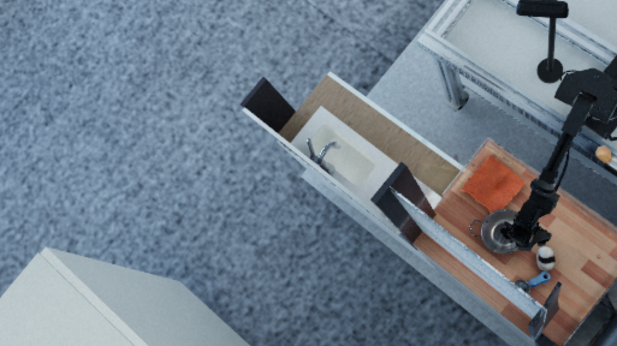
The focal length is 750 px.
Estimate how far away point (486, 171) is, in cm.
168.3
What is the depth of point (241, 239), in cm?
238.1
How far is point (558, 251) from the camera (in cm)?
163.1
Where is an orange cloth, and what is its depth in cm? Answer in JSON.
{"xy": [496, 176], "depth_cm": 168.0}
